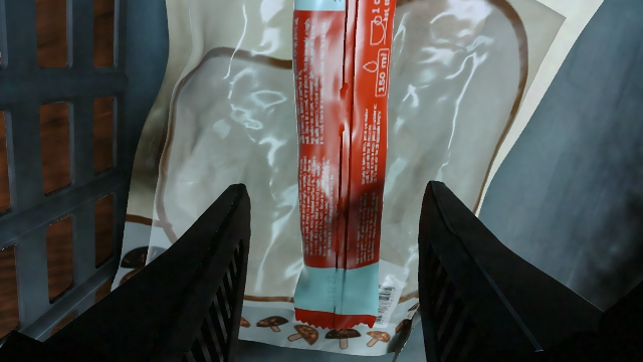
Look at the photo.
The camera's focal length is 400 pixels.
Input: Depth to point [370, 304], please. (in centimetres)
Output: Somewhere near 14.7 centimetres.
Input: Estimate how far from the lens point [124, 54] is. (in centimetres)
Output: Roughly 14.0 centimetres from the viewpoint.
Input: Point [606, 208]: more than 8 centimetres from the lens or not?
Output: yes
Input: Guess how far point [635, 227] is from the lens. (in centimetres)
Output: The camera is 17.5 centimetres from point [635, 227].
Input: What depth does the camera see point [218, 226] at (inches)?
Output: Maybe 3.3 inches.
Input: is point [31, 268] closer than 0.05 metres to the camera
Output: no
